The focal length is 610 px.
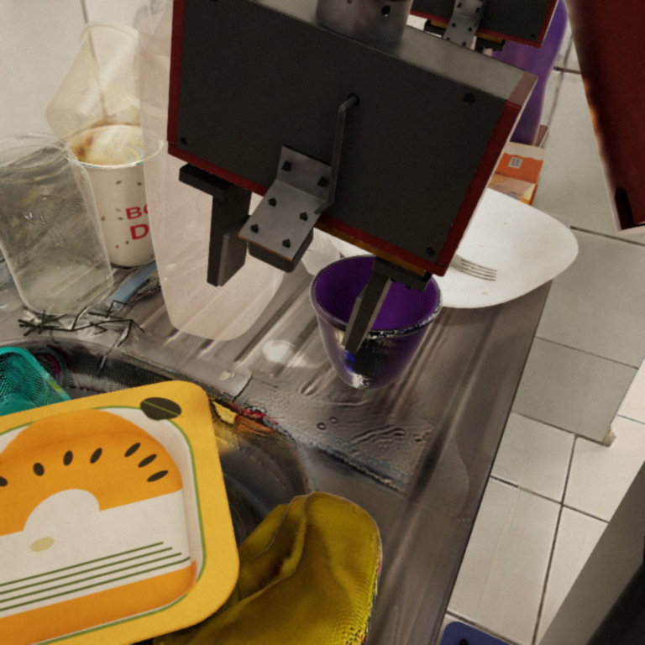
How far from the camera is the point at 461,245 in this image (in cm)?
63.9

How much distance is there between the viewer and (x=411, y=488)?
41.2 cm

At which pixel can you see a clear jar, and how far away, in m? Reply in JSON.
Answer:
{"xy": [44, 186], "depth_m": 0.465}

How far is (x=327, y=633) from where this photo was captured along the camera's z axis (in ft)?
0.942

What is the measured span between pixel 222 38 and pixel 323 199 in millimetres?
79

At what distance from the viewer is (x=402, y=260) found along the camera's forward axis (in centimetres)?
28.7

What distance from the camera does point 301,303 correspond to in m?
0.564

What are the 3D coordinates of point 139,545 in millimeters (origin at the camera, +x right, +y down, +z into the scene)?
(-110, 134, 368)

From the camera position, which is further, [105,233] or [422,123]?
[105,233]

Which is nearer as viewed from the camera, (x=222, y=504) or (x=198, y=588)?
(x=198, y=588)

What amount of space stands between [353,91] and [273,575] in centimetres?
24.5

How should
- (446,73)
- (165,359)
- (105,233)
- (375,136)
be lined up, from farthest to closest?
1. (105,233)
2. (165,359)
3. (375,136)
4. (446,73)

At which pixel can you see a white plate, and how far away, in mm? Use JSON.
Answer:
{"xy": [547, 251], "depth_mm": 606}

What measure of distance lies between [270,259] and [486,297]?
1.004ft

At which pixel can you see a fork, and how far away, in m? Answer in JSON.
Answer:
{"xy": [454, 263], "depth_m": 0.605}

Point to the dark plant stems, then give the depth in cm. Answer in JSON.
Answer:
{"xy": [33, 326], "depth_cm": 51.9}

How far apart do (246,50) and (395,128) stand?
71mm

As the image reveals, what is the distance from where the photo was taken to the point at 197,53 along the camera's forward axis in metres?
0.265

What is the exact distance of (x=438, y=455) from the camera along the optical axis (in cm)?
42.7

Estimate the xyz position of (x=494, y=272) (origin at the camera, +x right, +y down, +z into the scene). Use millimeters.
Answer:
(168, -49, 600)

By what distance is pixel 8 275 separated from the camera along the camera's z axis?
0.578 m
